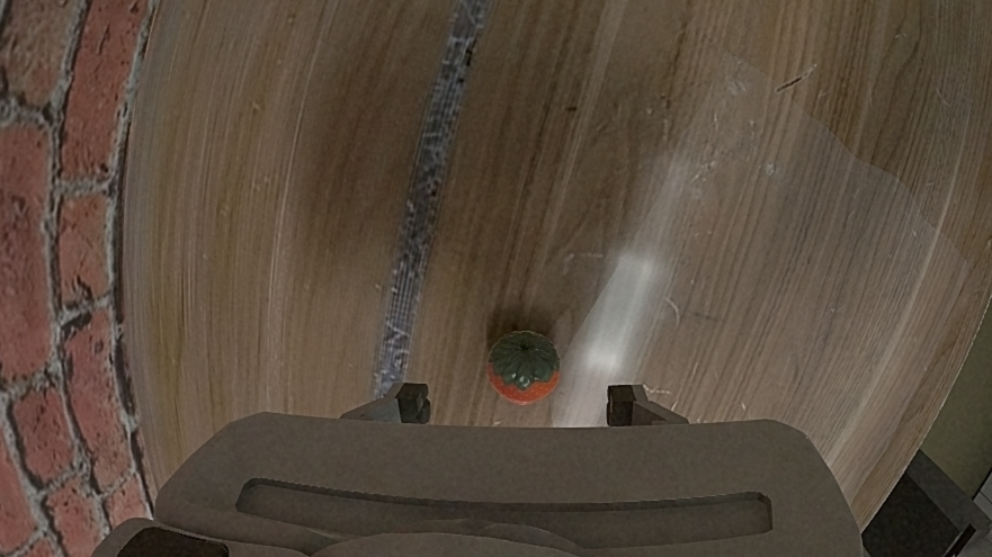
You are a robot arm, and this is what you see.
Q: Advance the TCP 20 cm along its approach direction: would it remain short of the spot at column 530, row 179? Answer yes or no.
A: no
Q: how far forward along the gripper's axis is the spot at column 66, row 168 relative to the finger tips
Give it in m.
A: about 0.028 m
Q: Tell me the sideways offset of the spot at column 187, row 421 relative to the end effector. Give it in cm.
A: left by 31.1 cm
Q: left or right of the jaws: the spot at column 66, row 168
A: left
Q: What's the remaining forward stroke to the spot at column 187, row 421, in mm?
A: about 91 mm
